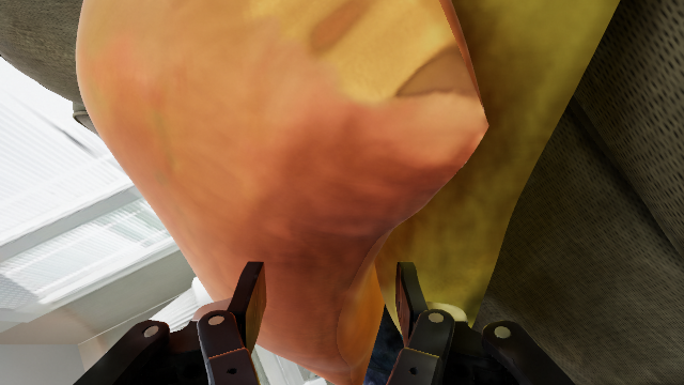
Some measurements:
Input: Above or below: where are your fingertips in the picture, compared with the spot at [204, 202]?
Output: below
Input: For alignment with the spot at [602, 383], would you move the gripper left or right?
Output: right
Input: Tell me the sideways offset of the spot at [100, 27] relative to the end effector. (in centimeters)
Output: 9.0 centimeters to the left
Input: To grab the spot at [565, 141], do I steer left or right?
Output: right
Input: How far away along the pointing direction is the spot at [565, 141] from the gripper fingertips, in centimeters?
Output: 6.2 centimeters
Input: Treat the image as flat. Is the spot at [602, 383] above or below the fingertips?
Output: below
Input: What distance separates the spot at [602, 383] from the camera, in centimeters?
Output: 36.8 centimeters
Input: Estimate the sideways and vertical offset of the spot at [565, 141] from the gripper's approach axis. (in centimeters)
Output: 12.2 centimeters to the right / 4.5 centimeters up
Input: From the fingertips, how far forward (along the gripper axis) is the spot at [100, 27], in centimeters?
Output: 1.9 centimeters
